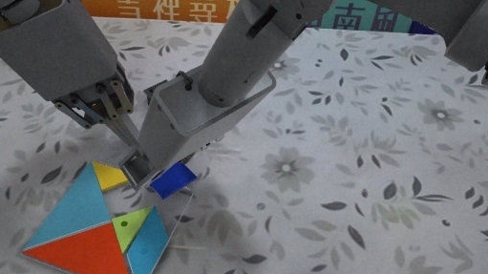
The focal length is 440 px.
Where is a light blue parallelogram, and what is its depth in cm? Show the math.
Position in the image: (144, 260)
Edge pixels: (132, 242), (159, 256)
Apparent size = sqrt((159 - 132)^2 + (256 - 242)^2) = 30 px
Physical size: about 3.4 cm
Distance from the camera = focal length * physical size / apparent size = 440 * 3.4 / 30 = 49.9 cm
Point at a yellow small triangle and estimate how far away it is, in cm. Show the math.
Position in the image: (111, 174)
Edge pixels: (97, 176), (119, 169)
Apparent size = sqrt((119 - 97)^2 + (176 - 169)^2) = 23 px
Physical size: about 2.8 cm
Distance from the camera = focal length * physical size / apparent size = 440 * 2.8 / 23 = 53.6 cm
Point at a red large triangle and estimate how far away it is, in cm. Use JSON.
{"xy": [78, 256], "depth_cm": 46.2}
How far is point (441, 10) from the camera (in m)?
0.22
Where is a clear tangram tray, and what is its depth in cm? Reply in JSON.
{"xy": [171, 211], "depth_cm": 51.0}
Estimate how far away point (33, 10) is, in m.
0.42
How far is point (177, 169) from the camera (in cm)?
51.7
